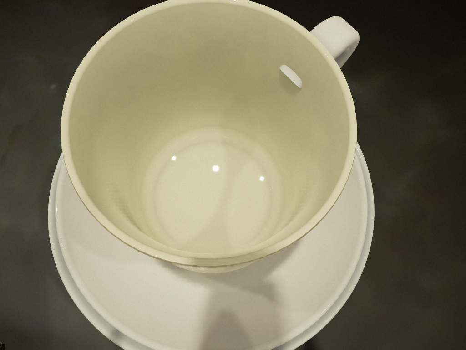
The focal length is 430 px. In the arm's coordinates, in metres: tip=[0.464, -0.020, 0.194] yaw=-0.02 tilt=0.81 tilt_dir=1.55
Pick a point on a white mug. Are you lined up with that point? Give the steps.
White mug: at (197, 115)
Going straight down, the gripper lands at: (218, 344)
Error right in the image ≈ -0.018 m
Error up in the image ≈ 0.103 m
Image right, in the arm's axes = (cos(yaw), sin(yaw)) = (cos(-0.02), sin(-0.02)) = (1.000, -0.020)
Image up, in the arm's axes = (-sin(yaw), cos(yaw)) = (0.020, 1.000)
Move = error right · image right + error up · image up = -0.018 · (1.000, -0.020) + 0.103 · (0.020, 1.000) = (-0.016, 0.103) m
Goal = tip + move = (0.464, -0.020) + (-0.016, 0.103) = (0.448, 0.083) m
Length of the move = √((-0.016)² + 0.103²) = 0.104 m
Lined up (within 0.02 m)? 0.104 ≥ 0.02, so no
